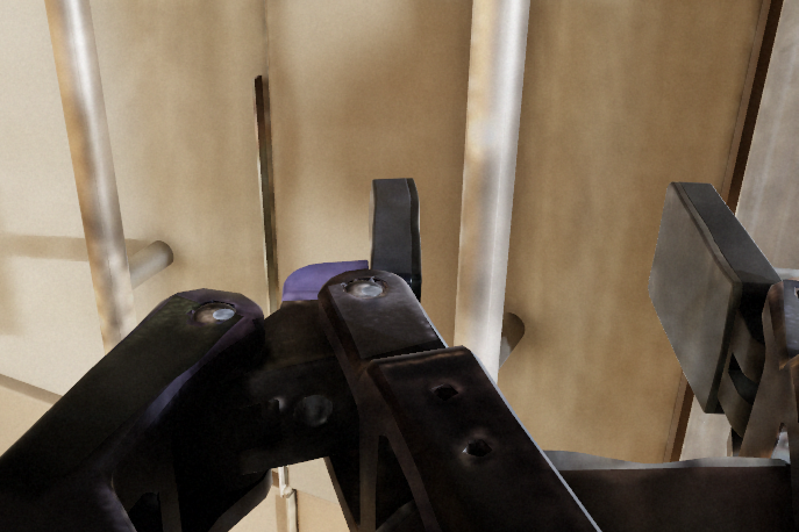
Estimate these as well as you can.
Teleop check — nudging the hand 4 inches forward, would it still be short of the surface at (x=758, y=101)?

no

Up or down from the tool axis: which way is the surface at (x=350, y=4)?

up

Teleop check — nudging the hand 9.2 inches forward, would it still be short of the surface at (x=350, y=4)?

no

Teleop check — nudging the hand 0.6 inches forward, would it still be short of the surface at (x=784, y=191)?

yes

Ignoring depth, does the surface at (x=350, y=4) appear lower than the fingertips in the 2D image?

no

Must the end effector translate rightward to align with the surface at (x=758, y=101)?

yes

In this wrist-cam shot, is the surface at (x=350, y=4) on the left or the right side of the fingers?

left

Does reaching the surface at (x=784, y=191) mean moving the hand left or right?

right

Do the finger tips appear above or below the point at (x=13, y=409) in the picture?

above

